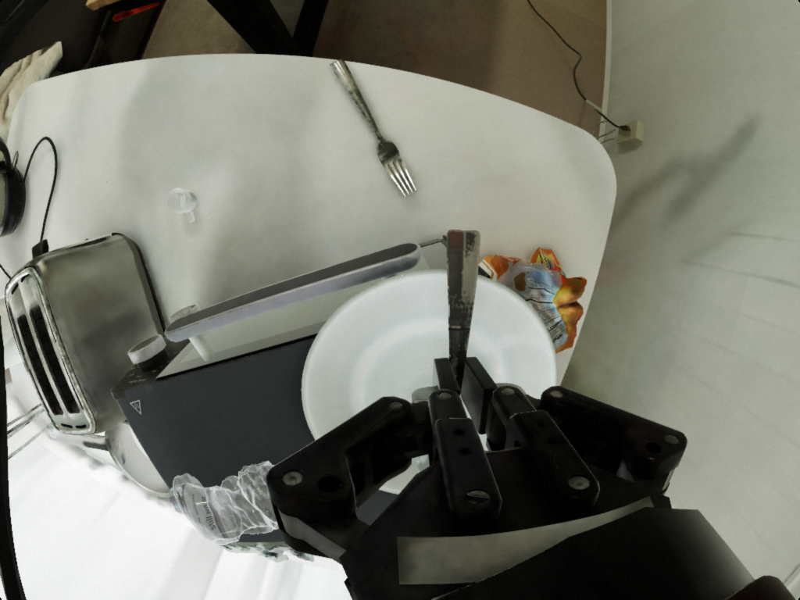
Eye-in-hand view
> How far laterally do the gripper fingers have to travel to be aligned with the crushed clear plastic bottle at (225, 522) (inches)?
left: 6.8
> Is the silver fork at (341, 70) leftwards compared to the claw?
Yep
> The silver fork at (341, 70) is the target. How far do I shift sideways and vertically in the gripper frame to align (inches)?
left: 3.7, up: 10.8
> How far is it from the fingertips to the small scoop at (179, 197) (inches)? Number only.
17.1
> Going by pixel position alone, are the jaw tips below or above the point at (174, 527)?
Above
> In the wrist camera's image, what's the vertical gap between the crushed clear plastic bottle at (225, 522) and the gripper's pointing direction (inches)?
down: 6.1
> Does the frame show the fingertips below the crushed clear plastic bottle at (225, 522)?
Nope
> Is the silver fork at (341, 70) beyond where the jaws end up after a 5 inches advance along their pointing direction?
Yep
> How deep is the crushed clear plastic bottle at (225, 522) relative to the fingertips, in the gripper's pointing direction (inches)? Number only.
0.9
